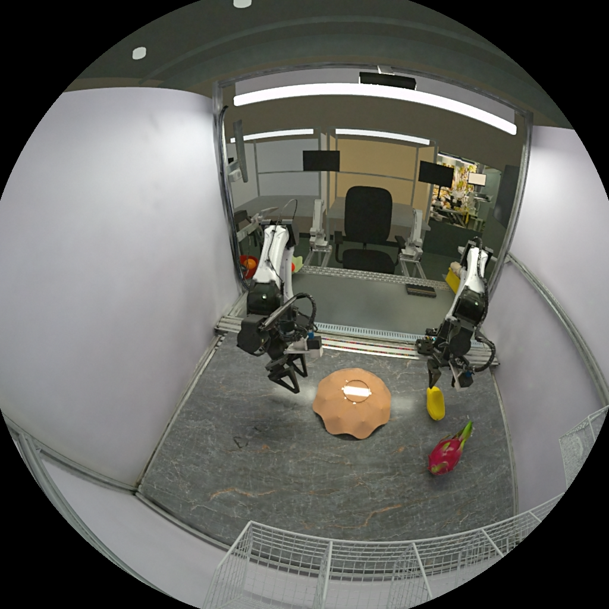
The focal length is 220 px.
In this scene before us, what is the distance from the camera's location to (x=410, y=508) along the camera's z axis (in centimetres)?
34.7

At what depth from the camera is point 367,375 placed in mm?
642

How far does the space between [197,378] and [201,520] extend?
500 mm

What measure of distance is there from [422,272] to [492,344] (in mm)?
980

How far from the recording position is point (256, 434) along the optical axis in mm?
550

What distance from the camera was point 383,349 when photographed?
2.601 feet

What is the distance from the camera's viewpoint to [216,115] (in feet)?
1.908

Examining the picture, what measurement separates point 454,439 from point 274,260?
0.709 meters

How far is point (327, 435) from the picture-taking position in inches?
21.54

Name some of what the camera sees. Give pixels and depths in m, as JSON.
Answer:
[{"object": "red dragon fruit", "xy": [449, 454], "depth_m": 0.388}, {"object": "light orange bowl", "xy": [357, 399], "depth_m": 0.565}, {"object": "white wire rack", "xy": [250, 523], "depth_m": 0.177}, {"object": "yellow long fruit", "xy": [436, 412], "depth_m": 0.521}]

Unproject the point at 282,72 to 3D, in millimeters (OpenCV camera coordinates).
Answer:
(-74, -792, 455)

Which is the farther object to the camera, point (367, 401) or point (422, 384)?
point (422, 384)

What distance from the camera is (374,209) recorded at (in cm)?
189.2

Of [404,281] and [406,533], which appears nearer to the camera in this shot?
[406,533]

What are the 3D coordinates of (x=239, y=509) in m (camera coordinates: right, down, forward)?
(-0.162, 0.516, 0.370)

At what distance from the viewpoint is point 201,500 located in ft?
1.232

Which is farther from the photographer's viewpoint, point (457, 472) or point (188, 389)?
point (188, 389)

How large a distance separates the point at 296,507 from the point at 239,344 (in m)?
0.440
